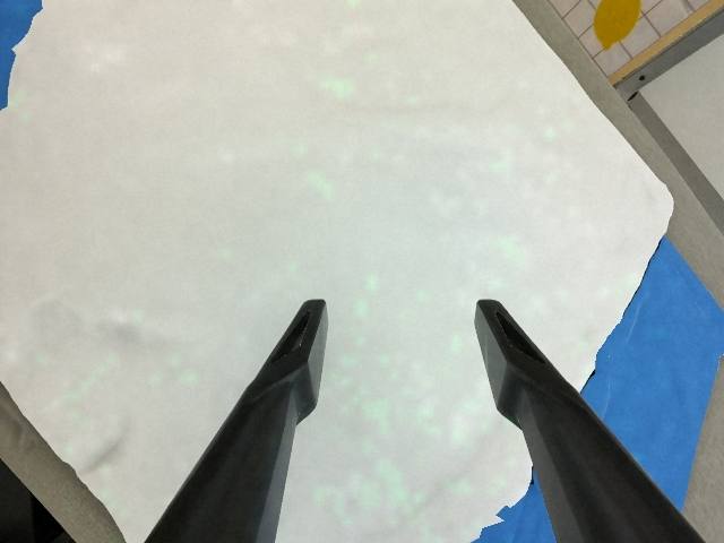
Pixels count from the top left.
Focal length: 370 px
Which lies nearer to the arm's fingertips, pixel <360, 490> or pixel <589, 119>?
pixel <360, 490>
Pixel <9, 263> closer than 40 cm to the fingertips?
yes
